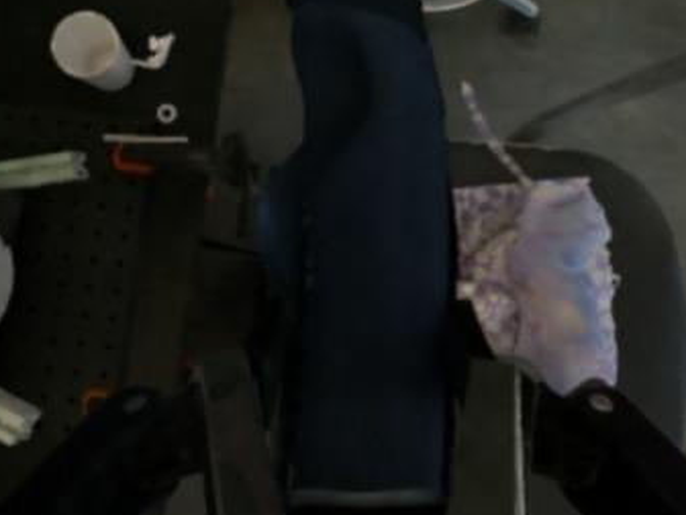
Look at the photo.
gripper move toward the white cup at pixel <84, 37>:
Left 26.6 cm; up 8.9 cm; forward 33.7 cm.
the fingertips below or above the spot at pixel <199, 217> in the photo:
Below.
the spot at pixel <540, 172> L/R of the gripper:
Right.
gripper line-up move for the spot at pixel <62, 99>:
Left 29.9 cm; up 3.4 cm.
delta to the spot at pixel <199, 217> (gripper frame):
Left 16.3 cm; down 7.1 cm; forward 28.3 cm.
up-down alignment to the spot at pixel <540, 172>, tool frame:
Down 5.6 cm.
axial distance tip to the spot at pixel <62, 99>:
33.3 cm.
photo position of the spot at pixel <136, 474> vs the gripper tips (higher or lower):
Lower.
